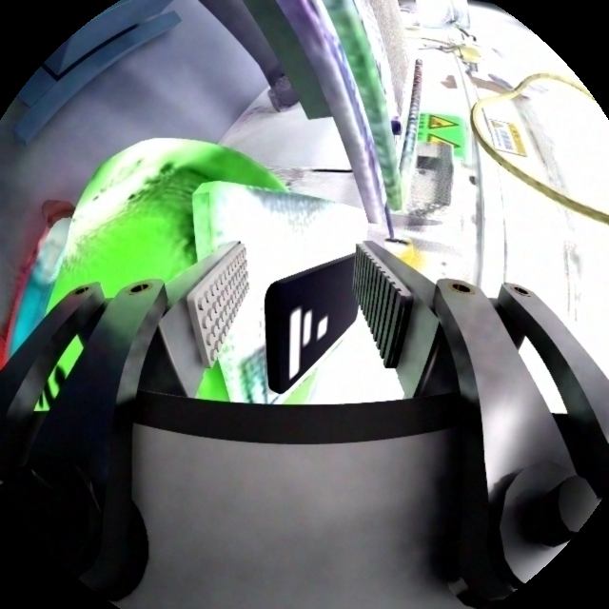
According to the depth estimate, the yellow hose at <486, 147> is 216 millimeters from the camera.
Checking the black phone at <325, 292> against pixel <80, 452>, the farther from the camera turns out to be the black phone at <325, 292>.
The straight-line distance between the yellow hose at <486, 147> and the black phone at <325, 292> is 308 millimeters.
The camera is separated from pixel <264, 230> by 119 millimeters.
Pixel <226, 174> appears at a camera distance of 149 millimeters.
